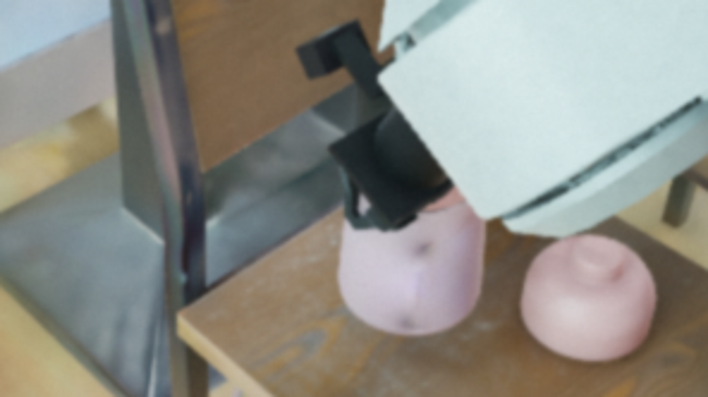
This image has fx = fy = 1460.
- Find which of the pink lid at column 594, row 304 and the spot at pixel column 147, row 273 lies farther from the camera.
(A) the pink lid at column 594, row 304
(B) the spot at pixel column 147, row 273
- B
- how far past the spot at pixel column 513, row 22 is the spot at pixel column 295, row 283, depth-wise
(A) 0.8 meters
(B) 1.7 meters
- A
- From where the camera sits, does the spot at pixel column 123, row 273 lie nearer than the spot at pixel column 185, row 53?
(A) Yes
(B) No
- B
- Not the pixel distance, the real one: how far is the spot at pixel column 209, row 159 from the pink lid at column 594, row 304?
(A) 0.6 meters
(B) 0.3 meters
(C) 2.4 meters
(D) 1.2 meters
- B
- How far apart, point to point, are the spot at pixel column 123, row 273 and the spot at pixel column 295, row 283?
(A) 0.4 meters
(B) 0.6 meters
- B
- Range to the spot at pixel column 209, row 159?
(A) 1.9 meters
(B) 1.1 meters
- B
